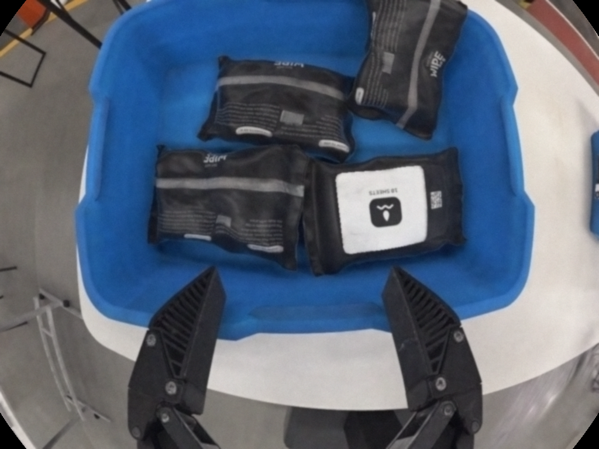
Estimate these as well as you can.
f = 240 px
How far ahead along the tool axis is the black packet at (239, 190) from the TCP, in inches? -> approx. 1.2 inches
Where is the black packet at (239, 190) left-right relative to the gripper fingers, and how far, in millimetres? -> left: 40 millimetres
